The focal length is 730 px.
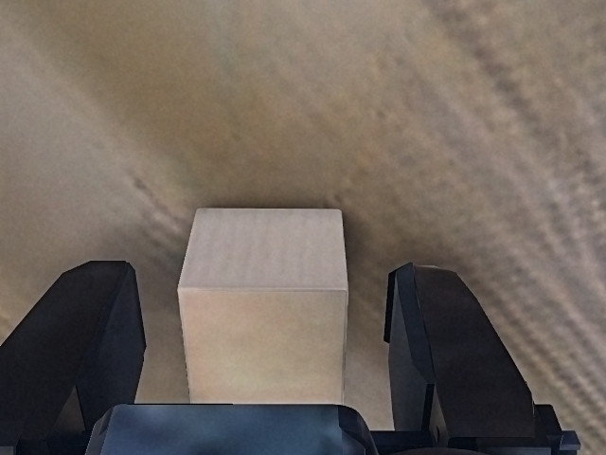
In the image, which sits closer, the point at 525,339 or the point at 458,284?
the point at 458,284

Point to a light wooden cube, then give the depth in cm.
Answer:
(268, 346), 13.5 cm

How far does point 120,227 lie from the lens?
155 mm

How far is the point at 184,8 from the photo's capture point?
0.130 meters

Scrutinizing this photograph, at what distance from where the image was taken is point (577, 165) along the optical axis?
0.482 ft

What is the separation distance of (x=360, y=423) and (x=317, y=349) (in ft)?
0.196

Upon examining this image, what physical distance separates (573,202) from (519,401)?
0.061 meters

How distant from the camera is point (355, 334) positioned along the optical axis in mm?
171

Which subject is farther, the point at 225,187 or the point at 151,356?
the point at 151,356

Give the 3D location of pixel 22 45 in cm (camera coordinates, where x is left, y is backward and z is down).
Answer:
(5.2, -13.4, -3.3)

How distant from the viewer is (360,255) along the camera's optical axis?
0.159 meters

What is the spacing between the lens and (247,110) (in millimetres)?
141

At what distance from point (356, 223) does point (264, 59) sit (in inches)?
1.59

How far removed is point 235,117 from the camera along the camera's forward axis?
14.1 centimetres

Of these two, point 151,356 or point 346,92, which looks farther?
point 151,356

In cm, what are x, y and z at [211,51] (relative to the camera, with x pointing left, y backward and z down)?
(1.7, -13.4, -3.2)

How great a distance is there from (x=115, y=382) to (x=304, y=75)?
65mm

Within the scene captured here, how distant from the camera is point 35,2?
0.425ft
